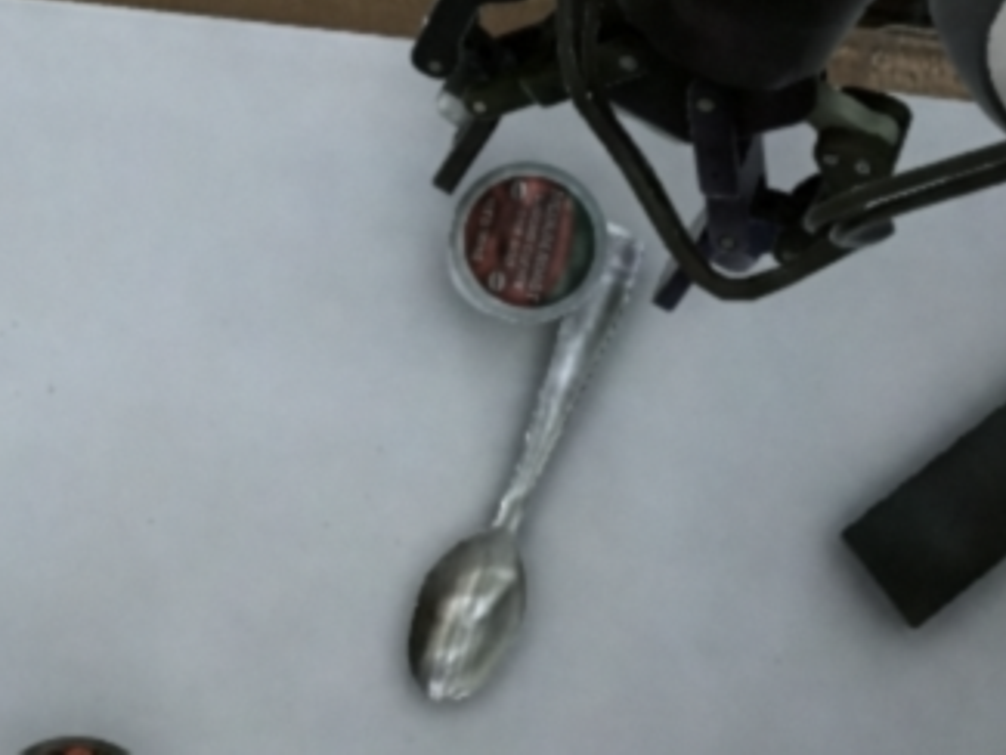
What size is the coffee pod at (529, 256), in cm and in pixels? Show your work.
Actual span ≈ 4.9 cm
Opposite edges: (529, 160), (529, 321)
Apparent span = 321 - 160 = 161 px
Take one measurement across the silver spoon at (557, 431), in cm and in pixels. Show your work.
Actual span ≈ 15.1 cm
Opposite edges: (425, 696), (640, 266)
Apparent span = √((640 - 425)² + (696 - 266)²) = 481 px
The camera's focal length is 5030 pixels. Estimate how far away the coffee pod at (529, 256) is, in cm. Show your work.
Depth = focal length · actual span / apparent span = 5030 · 4.9 / 161 = 153.1 cm
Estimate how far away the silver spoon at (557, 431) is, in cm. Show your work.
Depth = focal length · actual span / apparent span = 5030 · 15.1 / 481 = 157.9 cm
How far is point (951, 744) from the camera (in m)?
1.58
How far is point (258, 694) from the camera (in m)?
1.56
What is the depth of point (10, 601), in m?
1.55
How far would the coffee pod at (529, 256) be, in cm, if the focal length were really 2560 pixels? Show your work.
Depth = focal length · actual span / apparent span = 2560 · 4.9 / 161 = 77.9 cm
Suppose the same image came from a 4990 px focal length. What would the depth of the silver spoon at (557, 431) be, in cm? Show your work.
Depth = focal length · actual span / apparent span = 4990 · 15.1 / 481 = 156.7 cm
